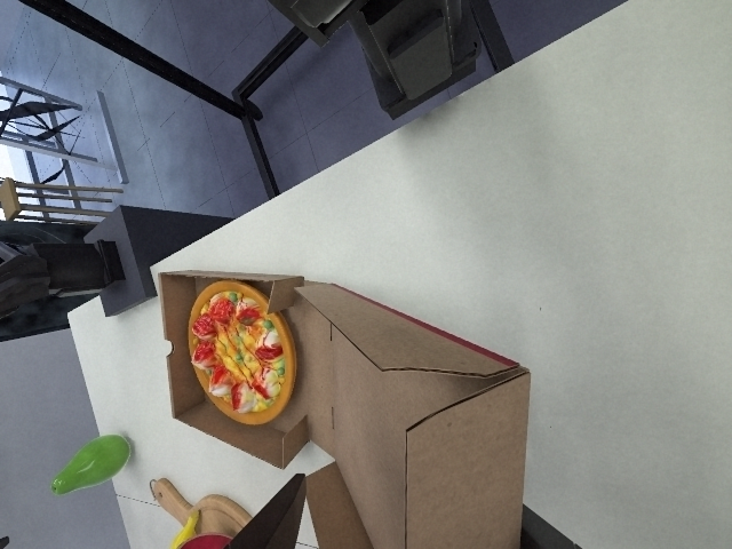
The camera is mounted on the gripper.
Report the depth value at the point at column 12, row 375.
~60.1 cm

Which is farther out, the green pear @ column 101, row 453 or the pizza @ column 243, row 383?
the green pear

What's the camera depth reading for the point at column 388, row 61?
~12.9 cm

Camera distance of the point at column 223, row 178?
~138.5 cm

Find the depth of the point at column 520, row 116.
~16.1 cm

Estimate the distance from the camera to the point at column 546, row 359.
~16.9 cm

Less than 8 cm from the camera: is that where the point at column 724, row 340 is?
no

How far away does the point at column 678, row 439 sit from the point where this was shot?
~14.6 cm

